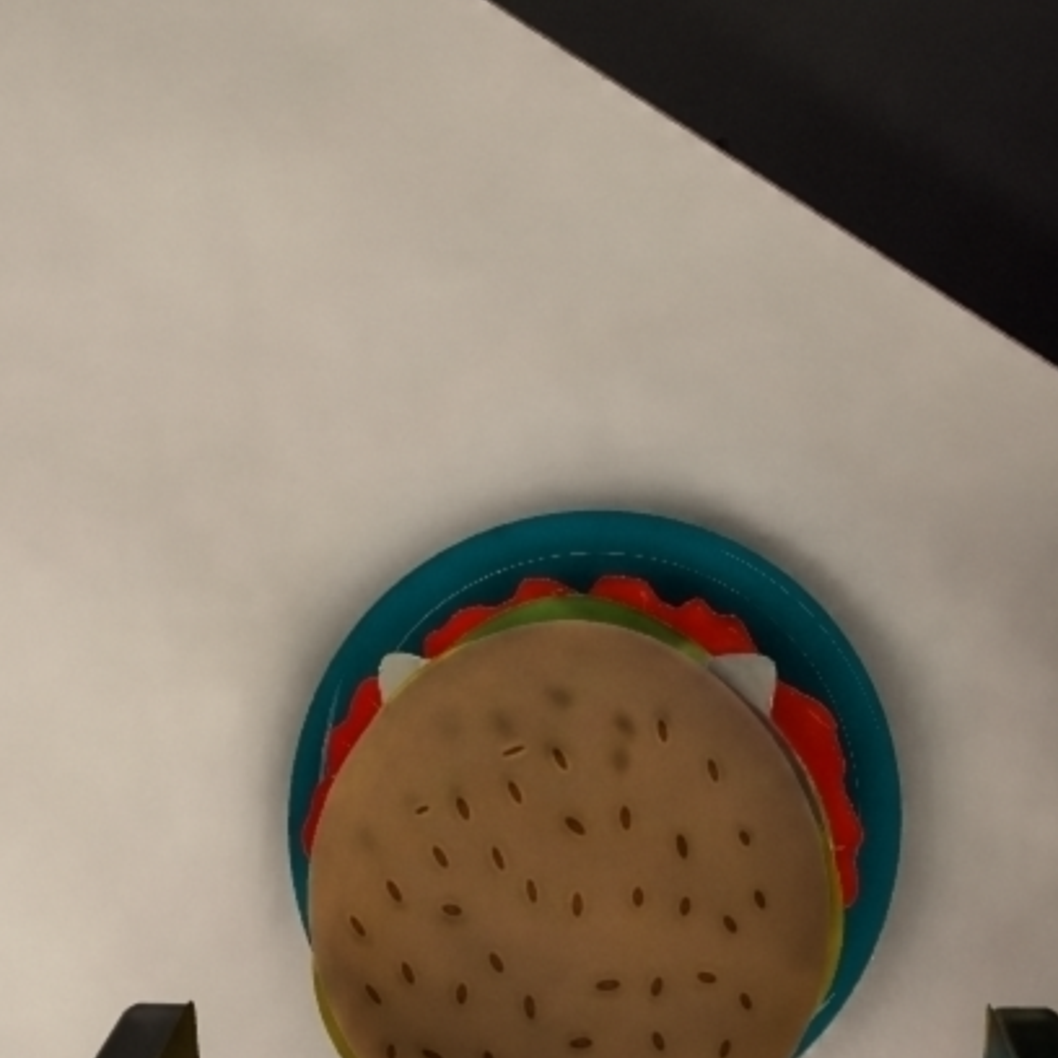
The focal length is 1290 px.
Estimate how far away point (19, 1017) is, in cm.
21.2
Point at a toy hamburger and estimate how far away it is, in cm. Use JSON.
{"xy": [646, 836], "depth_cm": 14.9}
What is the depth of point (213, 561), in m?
0.22
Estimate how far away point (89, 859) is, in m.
0.22
